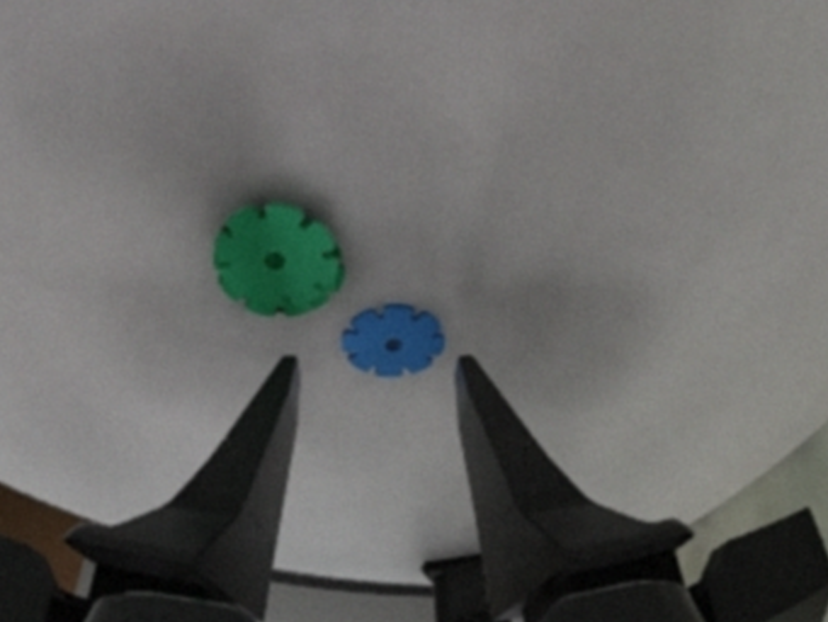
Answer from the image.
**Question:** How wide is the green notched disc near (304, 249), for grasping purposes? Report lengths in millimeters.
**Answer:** 29 mm.

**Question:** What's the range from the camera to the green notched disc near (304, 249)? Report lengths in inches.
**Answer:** 4.7 in.

